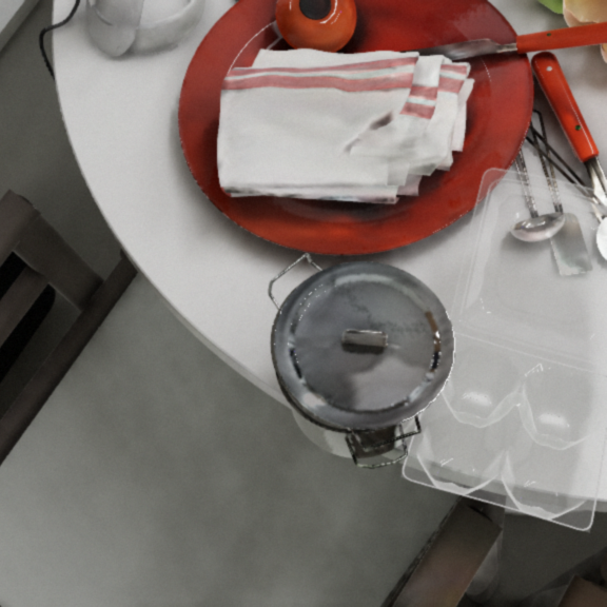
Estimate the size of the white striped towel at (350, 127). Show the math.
Real span ≈ 15.6 cm
Opposite edges: (219, 127), (452, 127)
Span in the image = 452 − 219 = 233 px
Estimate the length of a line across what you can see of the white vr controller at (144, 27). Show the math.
Real span ≈ 8.8 cm
Opposite edges: (88, 27), (195, 27)
Span in the image = 195 − 88 = 107 px
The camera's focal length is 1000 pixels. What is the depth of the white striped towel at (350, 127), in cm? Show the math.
Depth = focal length × real span / span in the image = 1000 × 15.6 / 233 = 67.0 cm
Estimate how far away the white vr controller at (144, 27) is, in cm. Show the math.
Depth = focal length × real span / span in the image = 1000 × 8.8 / 107 = 82.2 cm
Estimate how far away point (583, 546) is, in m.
1.288
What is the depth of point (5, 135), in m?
1.732
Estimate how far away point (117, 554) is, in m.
1.026
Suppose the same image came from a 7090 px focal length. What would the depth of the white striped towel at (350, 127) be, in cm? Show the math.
Depth = focal length × real span / span in the image = 7090 × 15.6 / 233 = 474.7 cm
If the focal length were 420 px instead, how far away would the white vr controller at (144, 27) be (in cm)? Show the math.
Depth = focal length × real span / span in the image = 420 × 8.8 / 107 = 34.5 cm
